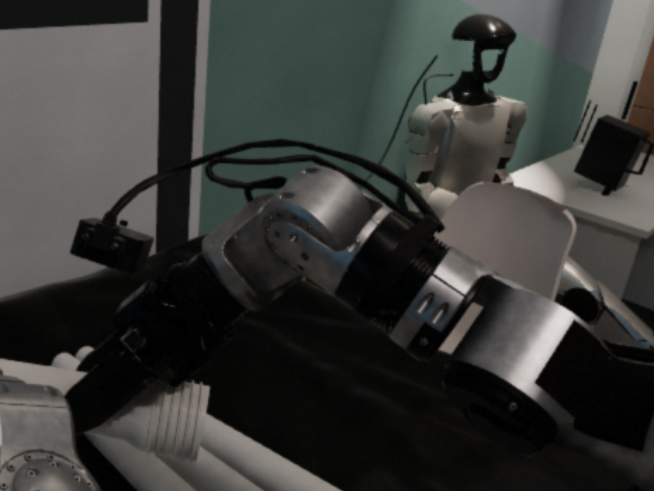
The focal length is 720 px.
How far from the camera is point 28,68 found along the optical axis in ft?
3.088

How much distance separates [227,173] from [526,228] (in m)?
0.573

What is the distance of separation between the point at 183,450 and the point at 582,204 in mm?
1899

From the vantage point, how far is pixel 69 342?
2.841 feet

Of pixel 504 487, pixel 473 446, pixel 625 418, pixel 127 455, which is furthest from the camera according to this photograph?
pixel 473 446

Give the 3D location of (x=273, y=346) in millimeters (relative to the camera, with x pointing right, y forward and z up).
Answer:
(-69, 925, -131)

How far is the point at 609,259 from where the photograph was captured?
211.4 cm

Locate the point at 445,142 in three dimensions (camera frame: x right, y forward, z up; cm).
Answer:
(27.9, 174.2, 24.4)

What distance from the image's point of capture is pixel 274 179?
0.444 meters

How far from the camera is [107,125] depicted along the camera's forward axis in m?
1.077

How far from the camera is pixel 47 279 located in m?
1.086

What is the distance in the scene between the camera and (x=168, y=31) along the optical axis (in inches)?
43.53

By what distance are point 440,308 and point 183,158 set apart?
915 mm

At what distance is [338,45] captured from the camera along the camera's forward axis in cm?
145.6

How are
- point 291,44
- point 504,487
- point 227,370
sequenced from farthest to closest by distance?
point 291,44 → point 227,370 → point 504,487

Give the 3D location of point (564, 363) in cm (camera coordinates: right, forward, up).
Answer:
(11.5, 36.1, -5.7)

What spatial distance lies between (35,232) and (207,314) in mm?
705

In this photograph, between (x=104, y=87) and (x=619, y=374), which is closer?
(x=619, y=374)

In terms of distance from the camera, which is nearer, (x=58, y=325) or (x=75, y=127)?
(x=58, y=325)

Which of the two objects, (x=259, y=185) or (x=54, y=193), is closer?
(x=259, y=185)

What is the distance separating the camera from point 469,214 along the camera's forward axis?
145.1 cm

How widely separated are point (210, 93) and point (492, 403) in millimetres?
970

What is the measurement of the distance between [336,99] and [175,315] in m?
1.145
